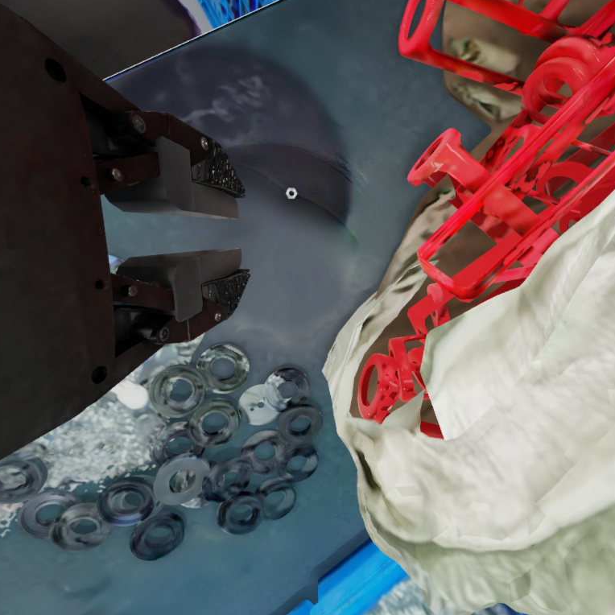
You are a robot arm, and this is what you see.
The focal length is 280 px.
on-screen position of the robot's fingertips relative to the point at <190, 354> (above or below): Above
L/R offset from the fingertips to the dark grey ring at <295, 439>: Right by 1 inch
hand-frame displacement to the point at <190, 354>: Left by 3 inches, then down by 4 inches, then forward by 1 inch
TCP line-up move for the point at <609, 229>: Right by 10 inches, then up by 0 inches
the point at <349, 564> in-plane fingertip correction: Right by 3 inches, then down by 15 inches
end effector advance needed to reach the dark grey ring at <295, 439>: 3 inches
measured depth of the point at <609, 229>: 7 inches
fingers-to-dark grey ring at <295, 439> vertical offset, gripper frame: Down by 8 inches
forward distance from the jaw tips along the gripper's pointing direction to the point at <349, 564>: 3 inches
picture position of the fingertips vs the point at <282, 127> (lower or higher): Lower
